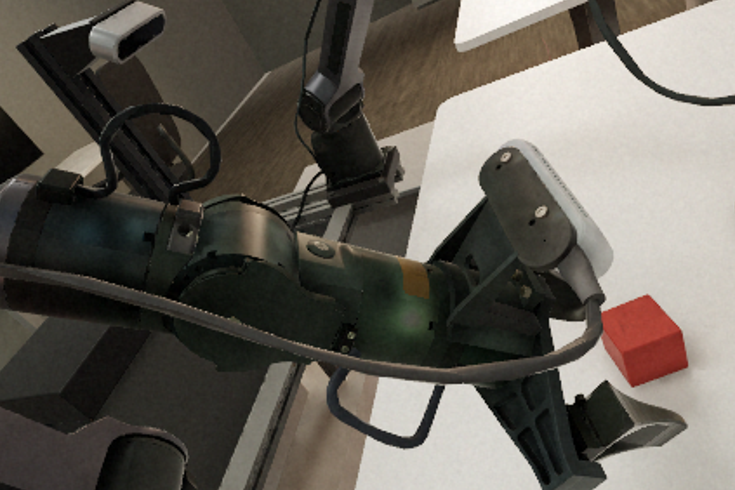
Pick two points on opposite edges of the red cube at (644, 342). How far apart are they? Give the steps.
Real span: about 6.9 cm
Edge pixels: (629, 300), (657, 378)
Span in pixels = sqrt((657 - 629)^2 + (378 - 300)^2) = 83 px
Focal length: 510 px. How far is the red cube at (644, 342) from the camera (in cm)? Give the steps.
Depth = focal length * real span / span in pixels = 510 * 6.9 / 83 = 42.4 cm
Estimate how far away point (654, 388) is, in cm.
43.4
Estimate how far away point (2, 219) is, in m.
0.19
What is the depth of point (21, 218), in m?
0.19
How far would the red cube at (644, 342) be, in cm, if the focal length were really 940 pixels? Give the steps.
Depth = focal length * real span / span in pixels = 940 * 6.9 / 83 = 78.1 cm
